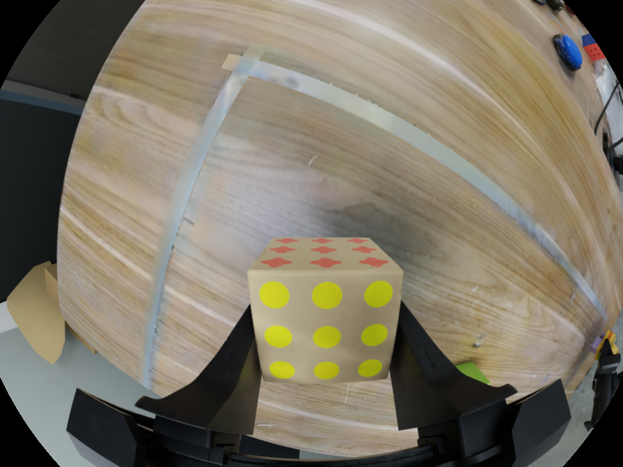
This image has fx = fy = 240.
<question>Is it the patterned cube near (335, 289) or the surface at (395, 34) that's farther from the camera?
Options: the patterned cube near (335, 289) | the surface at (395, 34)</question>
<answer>the surface at (395, 34)</answer>
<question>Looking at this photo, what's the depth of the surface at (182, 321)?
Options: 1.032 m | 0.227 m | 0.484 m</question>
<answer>0.227 m</answer>
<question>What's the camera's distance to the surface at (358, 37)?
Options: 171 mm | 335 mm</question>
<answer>171 mm</answer>
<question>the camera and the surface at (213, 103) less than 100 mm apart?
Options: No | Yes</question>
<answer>No</answer>
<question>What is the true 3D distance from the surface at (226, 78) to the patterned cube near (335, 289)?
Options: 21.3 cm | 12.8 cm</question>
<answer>21.3 cm</answer>
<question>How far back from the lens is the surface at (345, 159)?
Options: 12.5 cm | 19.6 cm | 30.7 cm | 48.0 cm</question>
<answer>19.6 cm</answer>
